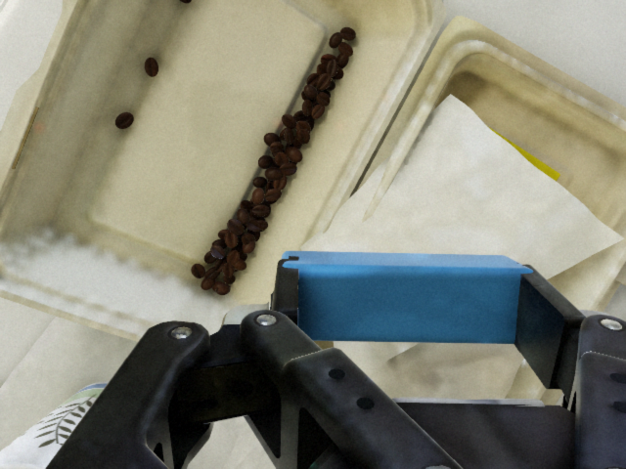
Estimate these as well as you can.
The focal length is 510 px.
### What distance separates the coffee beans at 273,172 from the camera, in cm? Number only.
30.1

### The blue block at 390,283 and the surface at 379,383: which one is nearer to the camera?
blue block at 390,283

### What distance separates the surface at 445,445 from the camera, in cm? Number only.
8.5

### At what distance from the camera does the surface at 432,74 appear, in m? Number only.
0.280

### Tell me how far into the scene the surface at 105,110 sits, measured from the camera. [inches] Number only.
10.9

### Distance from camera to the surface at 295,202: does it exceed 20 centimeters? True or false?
True.

